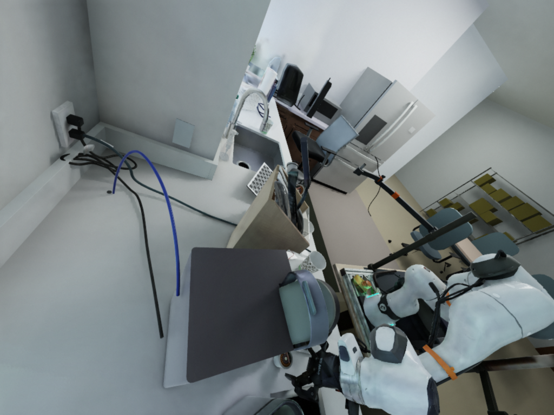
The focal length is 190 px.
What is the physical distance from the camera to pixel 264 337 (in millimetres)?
329

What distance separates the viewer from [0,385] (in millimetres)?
356

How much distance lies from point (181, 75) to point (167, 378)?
0.86 metres

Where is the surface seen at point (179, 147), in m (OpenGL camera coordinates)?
(-0.431, 0.268, -0.839)

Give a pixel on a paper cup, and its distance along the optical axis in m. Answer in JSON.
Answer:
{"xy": [315, 256], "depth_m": 0.870}

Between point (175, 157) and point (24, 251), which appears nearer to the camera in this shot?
point (24, 251)

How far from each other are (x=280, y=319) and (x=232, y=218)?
0.58m

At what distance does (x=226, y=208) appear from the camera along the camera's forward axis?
35.39 inches

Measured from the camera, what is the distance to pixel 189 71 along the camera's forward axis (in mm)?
638

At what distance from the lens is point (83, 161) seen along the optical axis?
0.65 metres

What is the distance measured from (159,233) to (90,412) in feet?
1.43

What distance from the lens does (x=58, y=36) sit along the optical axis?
17.78 inches

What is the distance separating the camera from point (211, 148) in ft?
2.82

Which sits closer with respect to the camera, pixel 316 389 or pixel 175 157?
pixel 316 389

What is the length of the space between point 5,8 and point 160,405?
2.764 ft

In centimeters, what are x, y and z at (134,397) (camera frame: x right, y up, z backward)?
(-31.8, -42.8, -42.4)

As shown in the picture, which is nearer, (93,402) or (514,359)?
(93,402)

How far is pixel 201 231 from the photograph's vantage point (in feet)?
2.50
